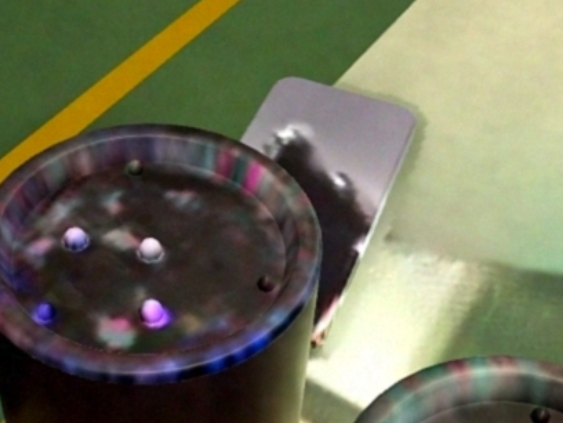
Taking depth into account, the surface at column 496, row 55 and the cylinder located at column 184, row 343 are 27.5 cm apart.
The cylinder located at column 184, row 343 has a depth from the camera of 20.5 cm.
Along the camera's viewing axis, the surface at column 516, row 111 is 41.4 cm out.
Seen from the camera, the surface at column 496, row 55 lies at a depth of 44.0 cm.
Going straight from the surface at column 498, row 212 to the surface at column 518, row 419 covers 18.3 cm.
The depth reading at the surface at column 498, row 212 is 37.3 cm.
